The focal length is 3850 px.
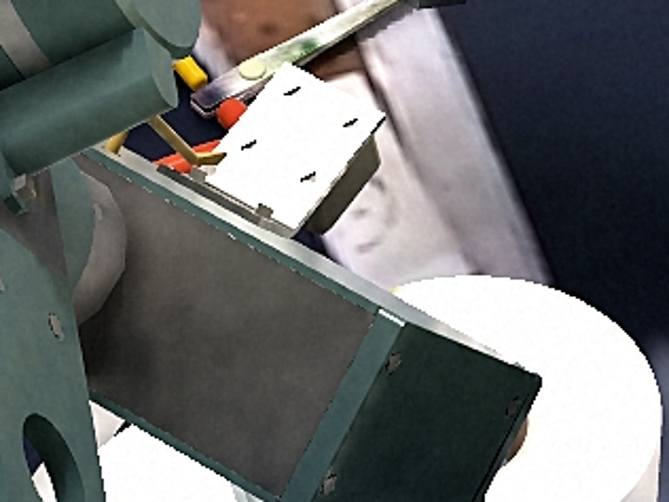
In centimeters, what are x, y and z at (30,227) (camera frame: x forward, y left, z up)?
(61.5, 4.9, 0.4)

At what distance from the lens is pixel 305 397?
0.74m

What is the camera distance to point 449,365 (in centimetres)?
76.1

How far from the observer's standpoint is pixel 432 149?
1.10m

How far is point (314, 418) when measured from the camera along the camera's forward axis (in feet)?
2.42

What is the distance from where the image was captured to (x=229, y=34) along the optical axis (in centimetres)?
113.4

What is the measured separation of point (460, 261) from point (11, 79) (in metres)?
0.47

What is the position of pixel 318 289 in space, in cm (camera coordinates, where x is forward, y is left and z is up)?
(74.2, 0.3, -0.7)

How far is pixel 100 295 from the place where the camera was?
0.76 meters

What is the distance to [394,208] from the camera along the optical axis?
108.5 centimetres

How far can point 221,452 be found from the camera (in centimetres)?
74.4

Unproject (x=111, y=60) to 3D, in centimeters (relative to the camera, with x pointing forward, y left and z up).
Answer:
(60.8, 3.5, 3.0)

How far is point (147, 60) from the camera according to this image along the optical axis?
605 millimetres
